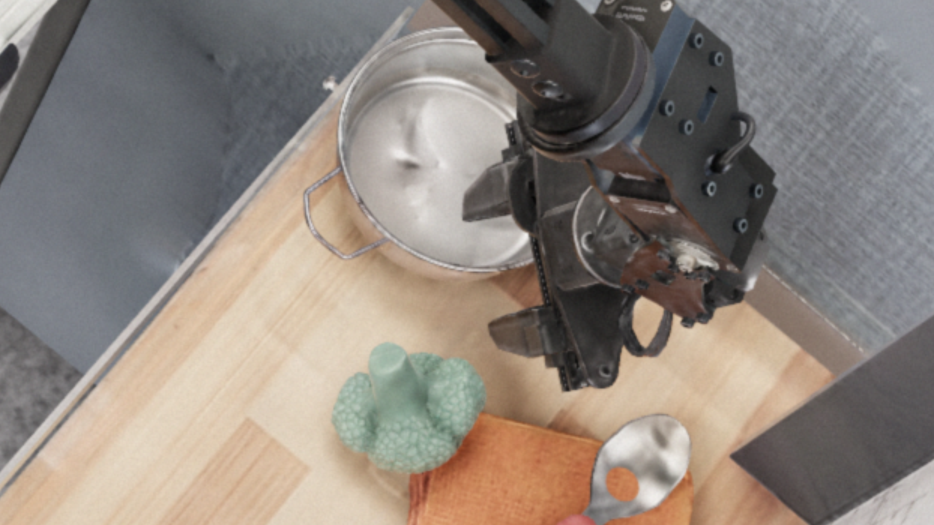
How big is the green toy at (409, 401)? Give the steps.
Physical size ≈ 4.7 cm
Edges: (371, 461), (439, 356)
Size in the image = √((439 − 371)² + (461 − 356)²) = 125 px
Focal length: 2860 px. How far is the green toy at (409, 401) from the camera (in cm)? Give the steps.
Depth = focal length × physical size ÷ size in the image = 2860 × 4.7 ÷ 125 = 107.5 cm
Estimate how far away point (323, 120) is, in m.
1.11
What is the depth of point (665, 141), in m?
0.87
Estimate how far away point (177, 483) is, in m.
1.04
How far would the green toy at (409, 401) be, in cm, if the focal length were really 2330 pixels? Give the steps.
Depth = focal length × physical size ÷ size in the image = 2330 × 4.7 ÷ 125 = 87.6 cm
